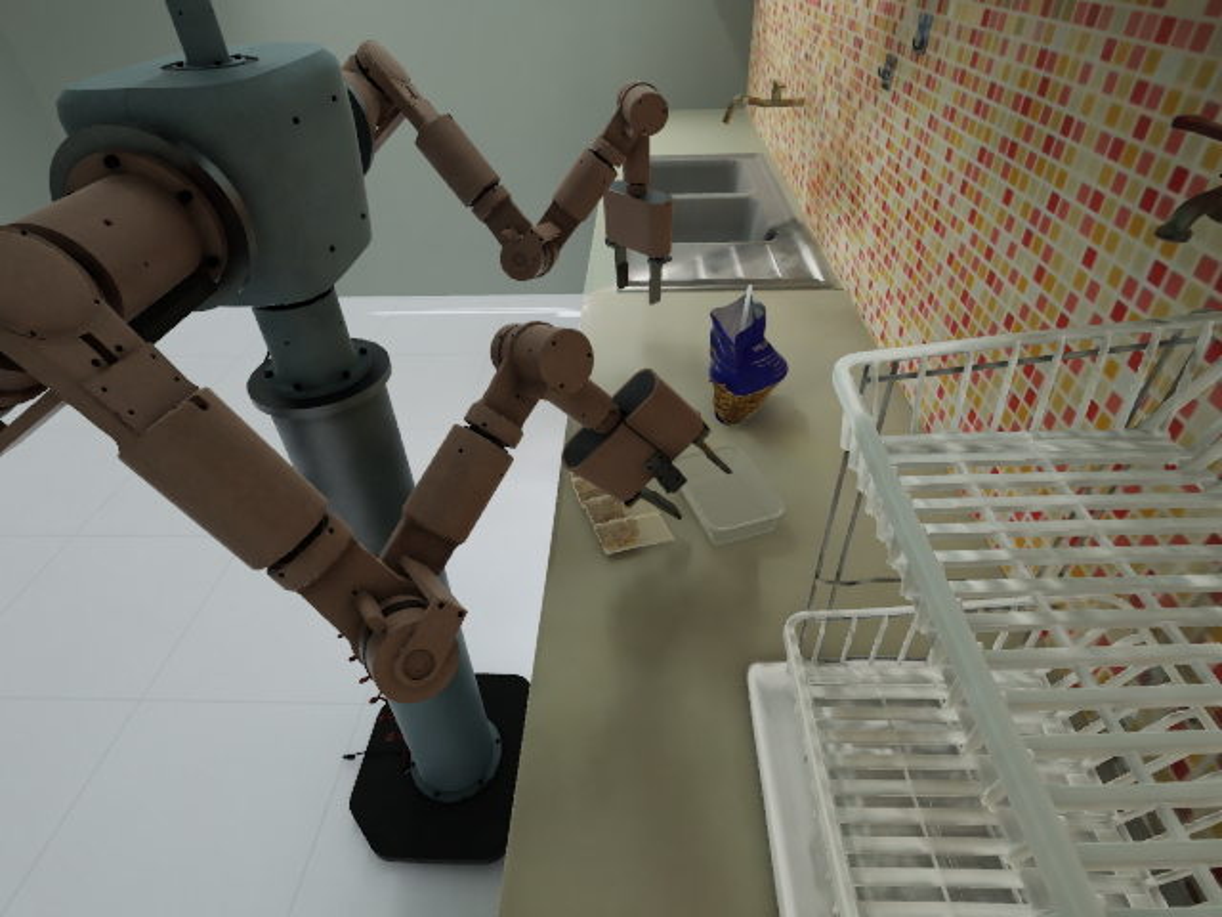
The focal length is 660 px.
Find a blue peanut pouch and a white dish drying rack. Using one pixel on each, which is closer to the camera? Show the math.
Blue peanut pouch: pixel (745, 358), depth ≈ 105.0 cm
White dish drying rack: pixel (1012, 793), depth ≈ 24.9 cm
Depths: 24.9 < 105.0
Closer: white dish drying rack
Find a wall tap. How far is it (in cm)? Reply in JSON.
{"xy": [1182, 230], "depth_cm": 47.9}
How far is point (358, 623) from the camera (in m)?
0.537
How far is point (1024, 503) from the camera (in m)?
0.440
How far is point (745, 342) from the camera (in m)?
1.040
